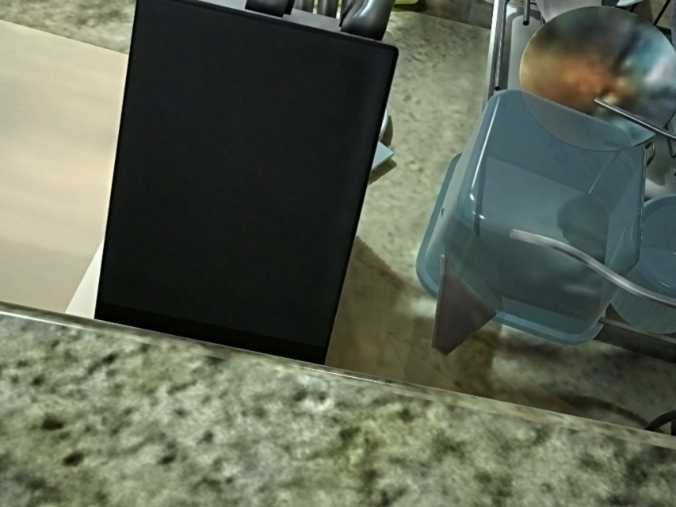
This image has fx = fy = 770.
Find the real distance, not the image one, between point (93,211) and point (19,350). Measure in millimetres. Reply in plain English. Looks like 183 millimetres.
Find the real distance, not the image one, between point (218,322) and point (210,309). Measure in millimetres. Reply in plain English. Looks like 8 millimetres.
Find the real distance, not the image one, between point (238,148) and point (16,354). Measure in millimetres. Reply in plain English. Looks like 141 millimetres.
